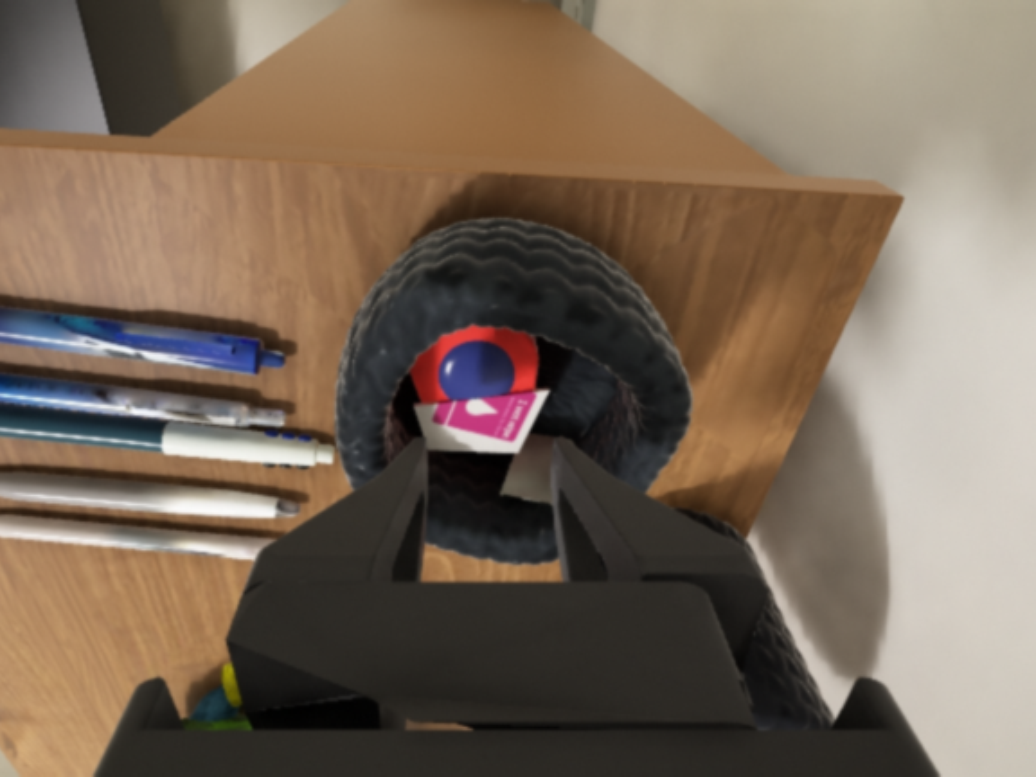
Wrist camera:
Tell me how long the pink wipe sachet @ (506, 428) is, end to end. Approximately 0.036 m
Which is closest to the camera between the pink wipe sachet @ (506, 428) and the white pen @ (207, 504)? The pink wipe sachet
